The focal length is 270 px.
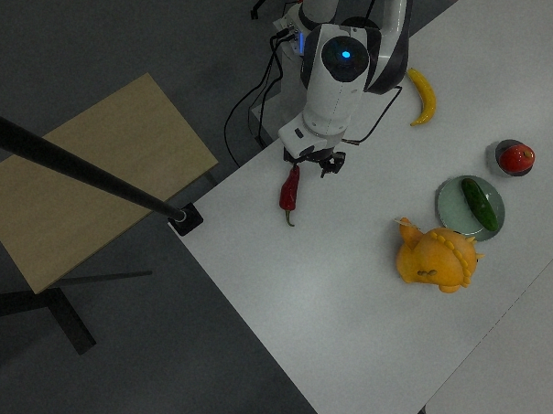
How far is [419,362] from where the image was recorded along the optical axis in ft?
2.31

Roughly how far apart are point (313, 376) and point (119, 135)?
2.960 ft

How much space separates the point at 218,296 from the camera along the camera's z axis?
4.794 ft

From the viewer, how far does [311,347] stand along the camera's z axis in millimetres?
710

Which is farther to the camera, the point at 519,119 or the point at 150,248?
the point at 150,248

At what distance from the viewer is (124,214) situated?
0.83 m

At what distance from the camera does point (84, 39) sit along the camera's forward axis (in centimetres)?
174.4

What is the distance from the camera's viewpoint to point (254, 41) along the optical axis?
69.13 inches

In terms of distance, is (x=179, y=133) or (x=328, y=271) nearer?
(x=328, y=271)

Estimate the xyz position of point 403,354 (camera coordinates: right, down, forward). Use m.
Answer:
(0.337, 0.391, 0.707)

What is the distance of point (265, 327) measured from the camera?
71.9 cm

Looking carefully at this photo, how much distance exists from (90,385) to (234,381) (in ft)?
2.28

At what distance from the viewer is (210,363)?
140.1cm

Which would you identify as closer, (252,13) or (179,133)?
(179,133)

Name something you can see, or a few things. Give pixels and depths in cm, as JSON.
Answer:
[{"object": "red chili pepper", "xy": [285, 201], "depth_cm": 74.3}, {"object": "yellow banana", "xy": [426, 94], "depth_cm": 81.9}, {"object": "red apple", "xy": [515, 156], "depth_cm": 73.8}, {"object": "yellow dinosaur plush toy", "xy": [439, 254], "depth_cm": 55.0}, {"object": "green cucumber", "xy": [467, 185], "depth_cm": 75.7}]

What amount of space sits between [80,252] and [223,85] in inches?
50.14

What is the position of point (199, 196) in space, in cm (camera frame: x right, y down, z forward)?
(-43.3, -6.2, 156.2)

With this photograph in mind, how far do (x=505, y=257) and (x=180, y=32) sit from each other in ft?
6.78
